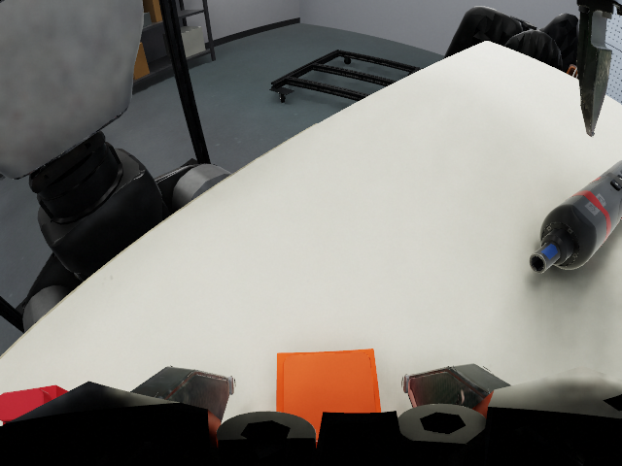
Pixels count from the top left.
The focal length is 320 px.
Q: 6.5 cm — is the electric screwdriver at (570,223) closer than that to the camera?
A: No
Q: What distance separates point (491,276) from the camera? [centimeters] Number only.
A: 13.7
Q: Are the camera and point (195,203) separated by more than 40 cm?
A: No
Q: How far off is point (217,126) from whoever took this picture? [centimeters] Number only.
A: 173.6
